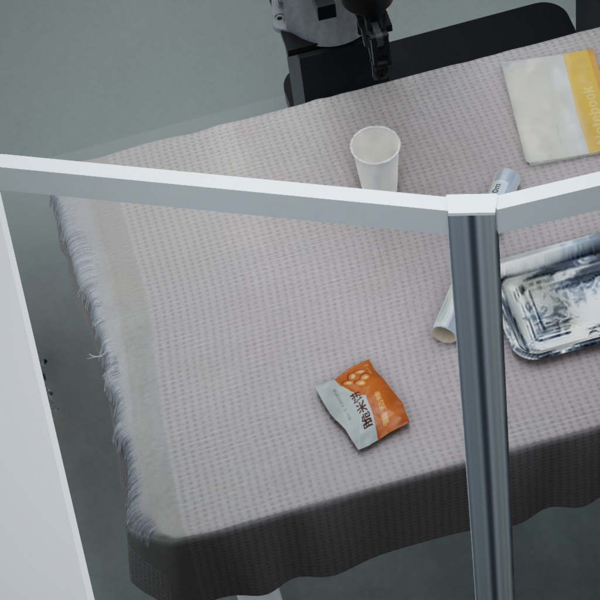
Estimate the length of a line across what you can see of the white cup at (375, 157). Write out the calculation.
Actual size ≈ 6.8 cm
Endpoints: (353, 156), (398, 159)
Apparent size = √((398 - 353)² + (159 - 156)²) = 45 px
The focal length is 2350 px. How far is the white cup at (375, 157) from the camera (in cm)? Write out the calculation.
Depth = focal length · actual size / apparent size = 2350 · 6.8 / 45 = 355.1 cm
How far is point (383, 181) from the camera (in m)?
3.461
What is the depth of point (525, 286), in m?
3.384
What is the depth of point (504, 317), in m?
3.335
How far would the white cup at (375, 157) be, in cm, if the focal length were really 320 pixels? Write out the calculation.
Depth = focal length · actual size / apparent size = 320 · 6.8 / 45 = 48.4 cm
